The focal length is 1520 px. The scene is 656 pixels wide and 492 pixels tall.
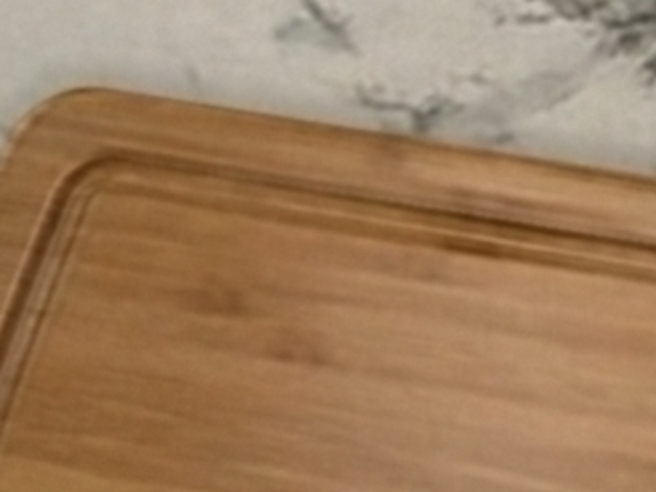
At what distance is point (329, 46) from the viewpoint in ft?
1.182

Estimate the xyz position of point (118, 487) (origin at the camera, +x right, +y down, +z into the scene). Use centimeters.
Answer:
(-4.3, 4.9, 31.0)

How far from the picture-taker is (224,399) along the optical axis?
1.036ft

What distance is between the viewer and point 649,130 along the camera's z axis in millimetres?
355

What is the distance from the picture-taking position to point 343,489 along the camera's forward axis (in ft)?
1.018

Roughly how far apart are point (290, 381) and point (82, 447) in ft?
0.147

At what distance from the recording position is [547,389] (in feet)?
1.039

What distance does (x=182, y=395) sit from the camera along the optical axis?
316 millimetres

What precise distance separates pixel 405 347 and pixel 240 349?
0.114 feet

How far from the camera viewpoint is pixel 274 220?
1.074 ft

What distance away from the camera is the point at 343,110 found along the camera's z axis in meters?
0.356

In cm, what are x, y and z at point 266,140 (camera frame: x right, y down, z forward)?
(-1.3, -2.3, 33.3)

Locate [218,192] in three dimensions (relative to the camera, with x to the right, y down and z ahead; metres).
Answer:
(-0.024, -0.012, 0.332)

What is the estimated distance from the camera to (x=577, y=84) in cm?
35.8
